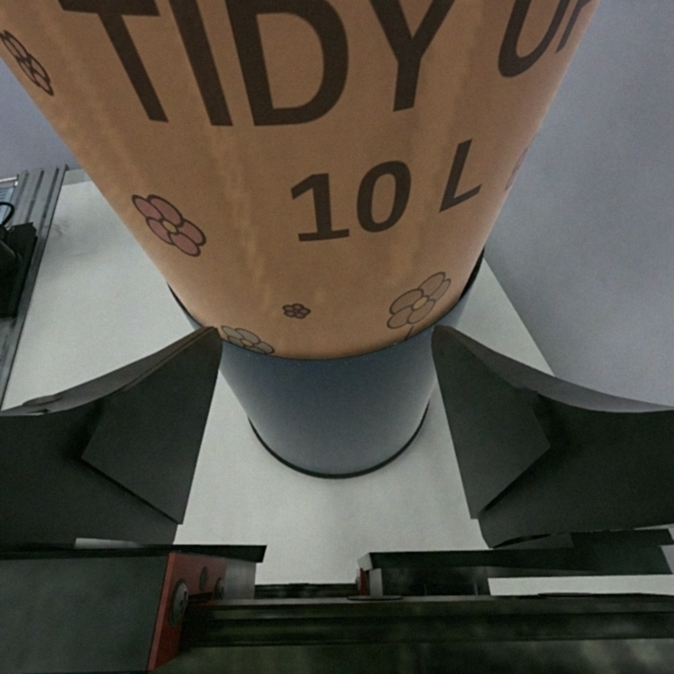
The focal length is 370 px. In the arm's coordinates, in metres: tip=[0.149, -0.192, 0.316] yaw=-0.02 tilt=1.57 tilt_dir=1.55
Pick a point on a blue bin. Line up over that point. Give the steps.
Blue bin: pixel (326, 430)
Going straight down, the gripper lands at: (343, 484)
Offset right in the picture ≈ -0.008 m
Offset up in the picture ≈ 0.012 m
Picture right, in the arm's axes = (cos(yaw), sin(yaw)) = (cos(-0.02), sin(-0.02)) = (1.000, -0.020)
Picture up, in the arm's axes = (-sin(yaw), cos(yaw)) = (0.020, 1.000)
Move = offset right × picture right + offset up × picture up = -0.008 × (1.000, -0.020) + 0.012 × (0.020, 1.000) = (-0.008, 0.012) m
Target = tip + move = (0.149, -0.192) + (-0.008, 0.012) = (0.141, -0.180) m
Distance to move = √((-0.008)² + 0.012²) = 0.014 m
Lined up before moving (within 0.02 m)? 0.014 < 0.02, so yes
